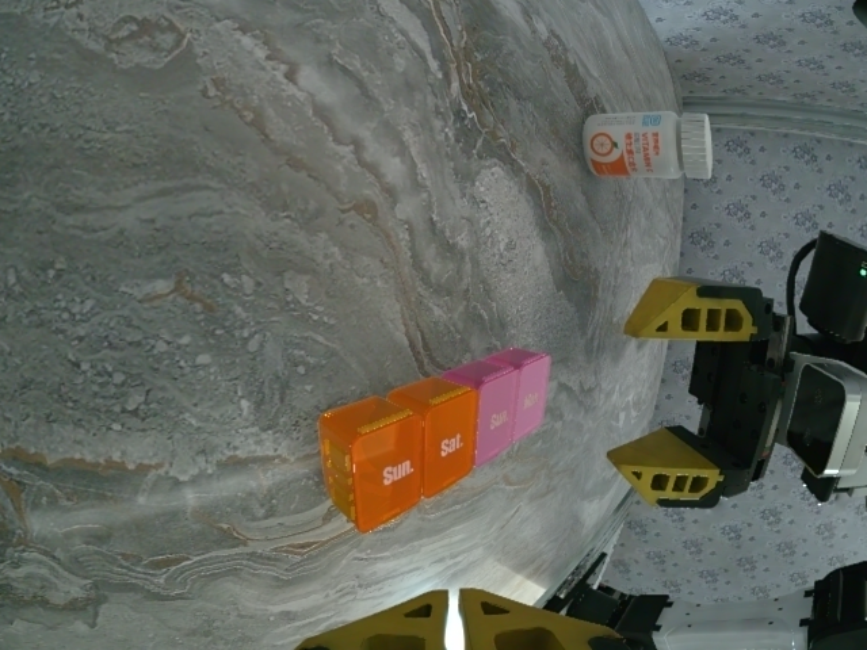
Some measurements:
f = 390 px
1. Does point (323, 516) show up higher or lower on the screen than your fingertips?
Point (323, 516) is higher in the picture.
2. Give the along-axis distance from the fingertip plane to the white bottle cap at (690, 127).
Something like 127 mm.
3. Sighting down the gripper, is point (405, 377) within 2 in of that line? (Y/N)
Y.
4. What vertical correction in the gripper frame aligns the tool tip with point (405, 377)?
Go 31 mm up.
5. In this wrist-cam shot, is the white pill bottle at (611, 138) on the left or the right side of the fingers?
I'm going with right.
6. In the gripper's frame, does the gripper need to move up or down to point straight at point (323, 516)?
Shift down.
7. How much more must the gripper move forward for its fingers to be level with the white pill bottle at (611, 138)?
161 mm from the fingertips.
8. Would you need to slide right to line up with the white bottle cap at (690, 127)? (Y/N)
Y.
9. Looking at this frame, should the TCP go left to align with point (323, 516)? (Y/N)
Y.
